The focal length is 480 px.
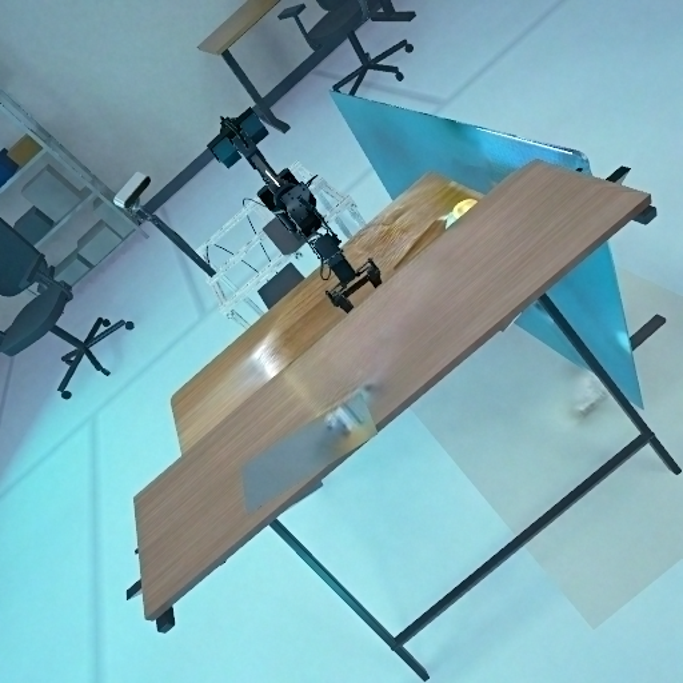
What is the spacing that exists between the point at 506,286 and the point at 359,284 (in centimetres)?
27.9

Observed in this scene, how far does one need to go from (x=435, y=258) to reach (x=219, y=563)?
1.645 ft

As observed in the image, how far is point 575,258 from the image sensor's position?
0.561 metres

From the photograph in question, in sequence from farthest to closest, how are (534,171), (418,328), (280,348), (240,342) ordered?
(240,342) → (280,348) → (534,171) → (418,328)

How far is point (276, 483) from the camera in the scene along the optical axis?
0.605 metres

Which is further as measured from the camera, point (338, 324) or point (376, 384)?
point (338, 324)

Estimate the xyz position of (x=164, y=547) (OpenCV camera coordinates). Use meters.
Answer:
(-0.240, 0.280, 0.646)

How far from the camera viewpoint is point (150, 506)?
0.711 meters

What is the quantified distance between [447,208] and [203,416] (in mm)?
664

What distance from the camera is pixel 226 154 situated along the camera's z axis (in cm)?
88.3

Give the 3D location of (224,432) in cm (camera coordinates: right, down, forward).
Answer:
(-17.6, 13.8, 71.6)

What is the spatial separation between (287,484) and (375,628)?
0.737m

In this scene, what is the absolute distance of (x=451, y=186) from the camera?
39.42 inches

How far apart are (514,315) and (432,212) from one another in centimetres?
47.5

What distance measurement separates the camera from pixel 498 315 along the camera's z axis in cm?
57.1

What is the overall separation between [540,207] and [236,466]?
1.783 ft

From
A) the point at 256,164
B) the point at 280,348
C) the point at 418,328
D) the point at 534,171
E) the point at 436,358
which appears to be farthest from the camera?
the point at 280,348

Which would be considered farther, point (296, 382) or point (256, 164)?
point (256, 164)

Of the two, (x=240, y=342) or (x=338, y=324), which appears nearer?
(x=338, y=324)

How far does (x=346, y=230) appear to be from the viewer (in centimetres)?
170.5

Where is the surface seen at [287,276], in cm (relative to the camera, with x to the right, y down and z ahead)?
(-18.4, -22.0, 161.6)

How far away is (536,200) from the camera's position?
2.120 ft

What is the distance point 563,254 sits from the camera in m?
0.572
